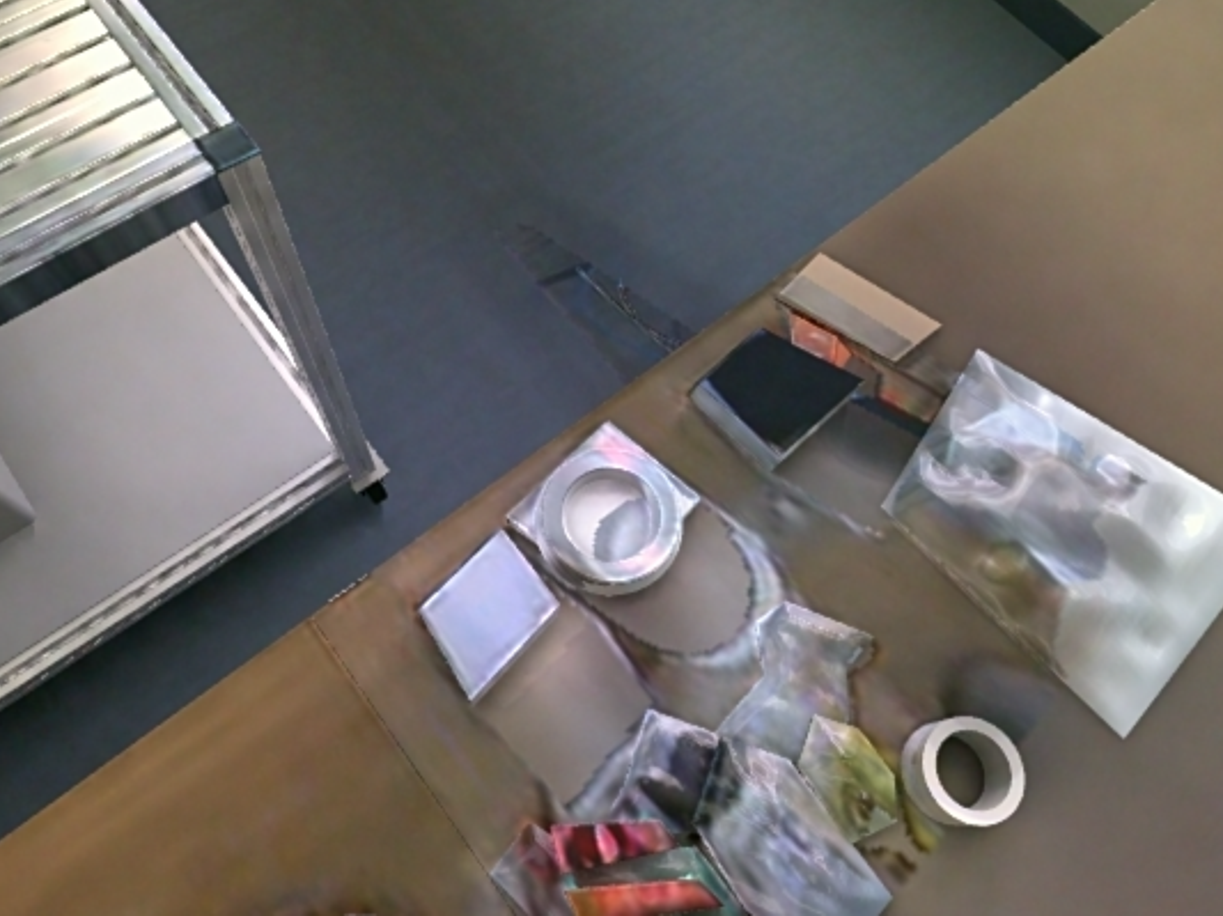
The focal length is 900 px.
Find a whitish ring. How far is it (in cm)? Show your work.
Location: (609, 483)
Opposite edges: (555, 573), (663, 466)
Span in the image = √((663 − 555)² + (573 − 466)²) = 152 px
Physical span ≈ 12.5 cm
Distance = focal length × physical span / span in the image = 900 × 12.5 / 152 = 74.0 cm
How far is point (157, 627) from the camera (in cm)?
141.3
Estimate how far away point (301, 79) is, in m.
1.836
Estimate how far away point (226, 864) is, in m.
0.616
